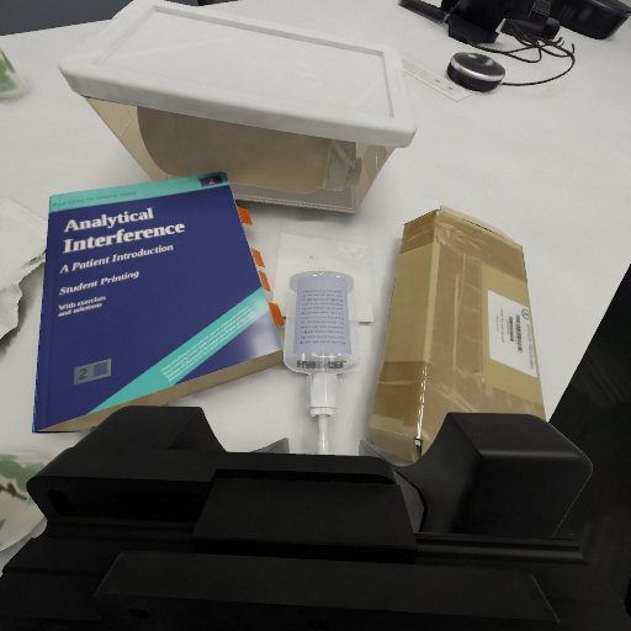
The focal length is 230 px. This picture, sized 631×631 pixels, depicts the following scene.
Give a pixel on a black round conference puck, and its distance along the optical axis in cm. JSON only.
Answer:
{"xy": [489, 75], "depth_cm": 53.4}

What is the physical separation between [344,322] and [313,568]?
0.192 meters

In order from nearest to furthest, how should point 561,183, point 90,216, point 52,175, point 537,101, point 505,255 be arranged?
point 90,216 → point 505,255 → point 52,175 → point 561,183 → point 537,101

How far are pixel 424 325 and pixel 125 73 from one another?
34.9cm

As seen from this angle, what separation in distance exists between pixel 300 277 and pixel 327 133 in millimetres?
141

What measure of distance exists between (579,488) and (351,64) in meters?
0.410

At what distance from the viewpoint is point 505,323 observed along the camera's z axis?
0.224 m

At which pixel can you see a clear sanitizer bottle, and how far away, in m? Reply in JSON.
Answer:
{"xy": [325, 334], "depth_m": 0.206}

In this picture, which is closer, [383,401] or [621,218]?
[383,401]

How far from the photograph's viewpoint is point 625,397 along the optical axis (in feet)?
3.455

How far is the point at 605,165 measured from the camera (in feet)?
1.568

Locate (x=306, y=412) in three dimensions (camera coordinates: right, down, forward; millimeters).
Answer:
(-9, 94, 221)

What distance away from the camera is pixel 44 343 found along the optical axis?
18.4cm

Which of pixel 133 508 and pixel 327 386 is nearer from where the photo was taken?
pixel 133 508

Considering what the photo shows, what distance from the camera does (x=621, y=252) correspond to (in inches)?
14.51

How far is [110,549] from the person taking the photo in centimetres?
3.3

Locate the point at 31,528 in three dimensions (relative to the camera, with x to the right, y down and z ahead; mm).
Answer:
(-206, 154, 165)

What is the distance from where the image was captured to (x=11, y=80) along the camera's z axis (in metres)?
0.357

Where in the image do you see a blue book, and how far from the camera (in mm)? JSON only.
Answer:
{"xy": [185, 285], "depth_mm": 214}

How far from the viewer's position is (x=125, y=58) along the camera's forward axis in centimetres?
22.2
